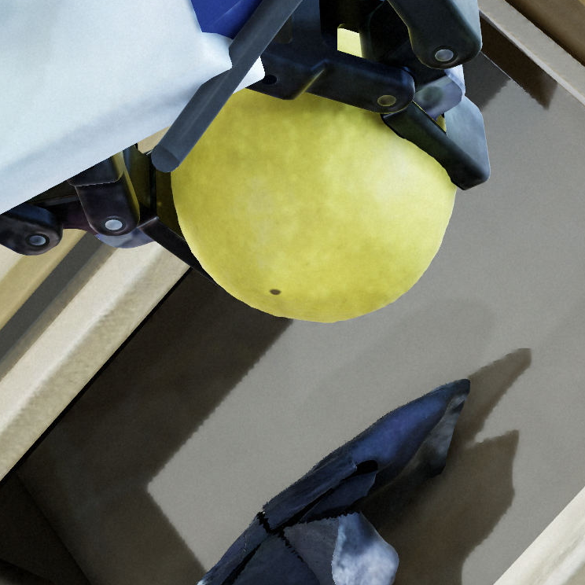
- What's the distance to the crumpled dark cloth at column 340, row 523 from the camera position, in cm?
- 85.6 centimeters
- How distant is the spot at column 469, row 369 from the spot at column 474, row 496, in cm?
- 5.7 centimeters
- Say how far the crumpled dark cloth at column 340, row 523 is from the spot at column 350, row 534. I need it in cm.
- 0.6 centimeters
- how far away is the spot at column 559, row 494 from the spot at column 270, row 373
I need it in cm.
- 16.7 centimeters
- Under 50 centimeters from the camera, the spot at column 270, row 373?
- No
